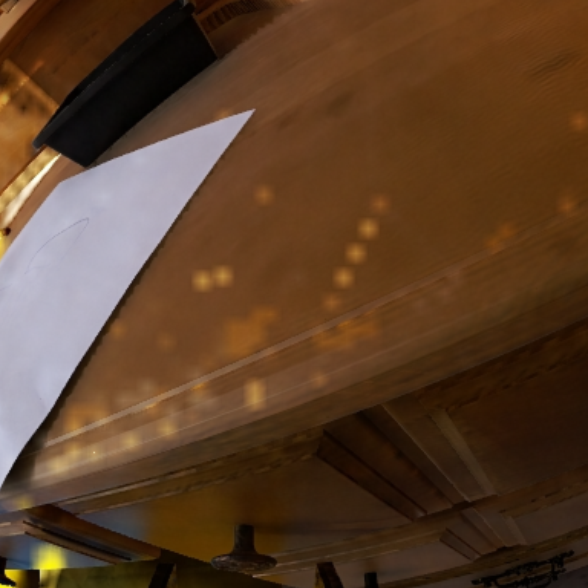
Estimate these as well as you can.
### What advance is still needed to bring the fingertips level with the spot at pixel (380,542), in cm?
Roughly 8.0 cm

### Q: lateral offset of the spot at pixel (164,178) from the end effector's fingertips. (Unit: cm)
4.0 cm to the left

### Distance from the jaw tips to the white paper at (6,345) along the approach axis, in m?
Roughly 0.049 m

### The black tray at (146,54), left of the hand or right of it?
Left

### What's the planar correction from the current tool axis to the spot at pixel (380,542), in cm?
8.4 cm to the right, then 1.8 cm down

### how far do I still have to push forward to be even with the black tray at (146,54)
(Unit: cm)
Roughly 10.0 cm

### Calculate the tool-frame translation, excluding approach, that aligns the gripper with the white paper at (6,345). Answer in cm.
13.1 cm to the left, then 10.2 cm up

